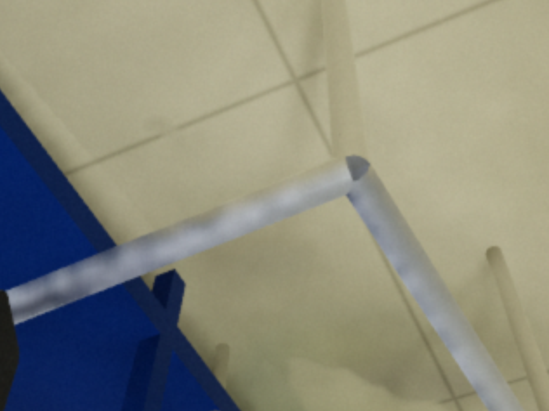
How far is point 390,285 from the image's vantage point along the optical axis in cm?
100.4

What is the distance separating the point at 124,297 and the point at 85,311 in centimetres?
5.3

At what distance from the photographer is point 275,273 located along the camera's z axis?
997mm

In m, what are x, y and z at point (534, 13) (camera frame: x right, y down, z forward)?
(0.285, -0.211, 0.769)

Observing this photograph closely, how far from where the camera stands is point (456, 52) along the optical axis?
800mm

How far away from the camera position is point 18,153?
0.754m

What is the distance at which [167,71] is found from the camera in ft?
2.709

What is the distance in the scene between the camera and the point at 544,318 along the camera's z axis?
1.032 metres

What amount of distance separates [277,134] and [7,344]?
2.505 ft

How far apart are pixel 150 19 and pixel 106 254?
420mm

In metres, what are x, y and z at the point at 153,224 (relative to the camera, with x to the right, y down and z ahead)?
(-0.156, 0.024, 0.954)

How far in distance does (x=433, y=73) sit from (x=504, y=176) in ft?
0.573

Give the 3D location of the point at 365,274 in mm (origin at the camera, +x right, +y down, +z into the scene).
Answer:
(126, 94, 994)

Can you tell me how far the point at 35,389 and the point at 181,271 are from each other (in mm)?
235

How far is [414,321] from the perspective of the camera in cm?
104.3

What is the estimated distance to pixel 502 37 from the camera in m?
0.787

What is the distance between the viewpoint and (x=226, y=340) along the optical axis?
3.525 ft
